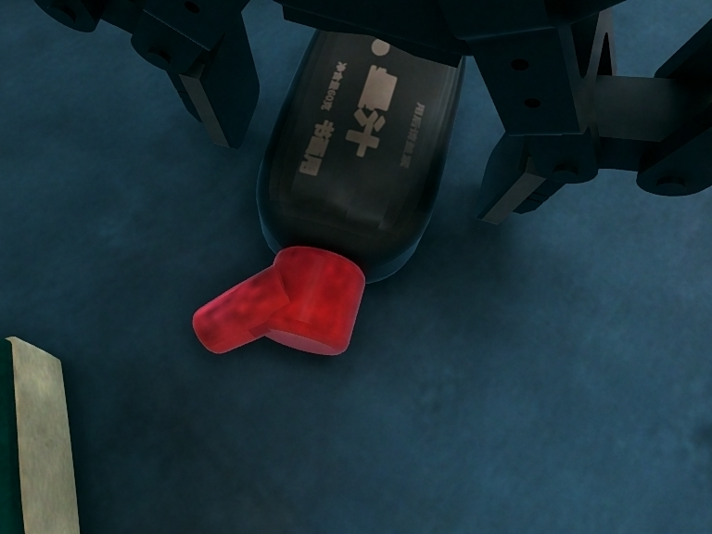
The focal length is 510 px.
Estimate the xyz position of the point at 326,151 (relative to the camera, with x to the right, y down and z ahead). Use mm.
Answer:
(-7, -29, 126)

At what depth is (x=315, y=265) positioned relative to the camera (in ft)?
0.390

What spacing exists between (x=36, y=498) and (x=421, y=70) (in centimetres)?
13.5

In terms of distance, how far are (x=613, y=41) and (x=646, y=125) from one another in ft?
0.059

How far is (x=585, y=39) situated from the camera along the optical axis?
8.4 centimetres

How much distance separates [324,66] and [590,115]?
75mm

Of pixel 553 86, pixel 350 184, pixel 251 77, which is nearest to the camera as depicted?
pixel 553 86

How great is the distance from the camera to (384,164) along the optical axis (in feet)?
0.413

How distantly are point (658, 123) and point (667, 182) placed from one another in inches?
0.44

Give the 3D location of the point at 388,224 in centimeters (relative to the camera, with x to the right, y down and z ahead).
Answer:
(0.8, -1.0, 12.1)

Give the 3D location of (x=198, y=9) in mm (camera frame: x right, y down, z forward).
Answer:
(-25, -41, 82)

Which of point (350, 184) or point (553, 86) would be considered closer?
point (553, 86)

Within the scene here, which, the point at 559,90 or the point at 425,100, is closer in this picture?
the point at 559,90

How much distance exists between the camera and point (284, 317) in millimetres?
114

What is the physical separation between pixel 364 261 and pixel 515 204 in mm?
41

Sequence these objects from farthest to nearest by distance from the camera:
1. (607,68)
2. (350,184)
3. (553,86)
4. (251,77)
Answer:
(251,77), (350,184), (607,68), (553,86)

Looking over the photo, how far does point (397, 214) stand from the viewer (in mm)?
122

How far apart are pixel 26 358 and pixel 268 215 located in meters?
0.062

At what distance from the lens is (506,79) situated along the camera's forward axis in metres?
0.075

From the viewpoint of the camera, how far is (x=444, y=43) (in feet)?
0.264

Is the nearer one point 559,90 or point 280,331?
point 559,90

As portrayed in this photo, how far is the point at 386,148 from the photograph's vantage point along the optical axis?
128mm

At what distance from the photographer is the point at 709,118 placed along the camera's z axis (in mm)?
81
